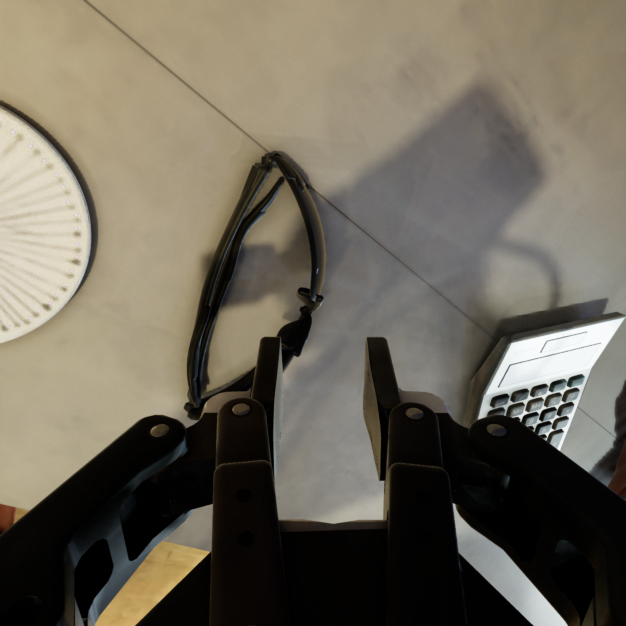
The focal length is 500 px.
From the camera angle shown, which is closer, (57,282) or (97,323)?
(57,282)

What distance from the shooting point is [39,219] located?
0.20 metres

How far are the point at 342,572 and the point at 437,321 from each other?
0.24 meters

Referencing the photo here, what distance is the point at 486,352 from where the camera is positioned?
1.142 ft

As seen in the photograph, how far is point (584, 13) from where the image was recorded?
0.26 m

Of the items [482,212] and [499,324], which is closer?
[482,212]

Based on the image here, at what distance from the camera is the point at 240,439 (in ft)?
0.37

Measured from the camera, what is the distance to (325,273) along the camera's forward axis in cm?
27.2

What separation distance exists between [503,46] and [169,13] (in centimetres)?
16.4

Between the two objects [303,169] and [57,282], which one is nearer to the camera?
[57,282]

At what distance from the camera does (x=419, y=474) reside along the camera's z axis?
0.10 meters

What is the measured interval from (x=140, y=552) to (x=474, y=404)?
281mm

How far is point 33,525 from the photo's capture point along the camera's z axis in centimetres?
9.3

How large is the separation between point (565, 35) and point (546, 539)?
265 mm

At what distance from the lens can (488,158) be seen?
280 mm

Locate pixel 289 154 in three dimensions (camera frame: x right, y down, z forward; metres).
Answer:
(-0.011, -0.074, 0.236)

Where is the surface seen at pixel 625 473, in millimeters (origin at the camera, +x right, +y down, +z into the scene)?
(277, 142, 446)

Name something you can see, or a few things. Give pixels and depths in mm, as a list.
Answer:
- black sunglasses [294, 337]: 247 mm
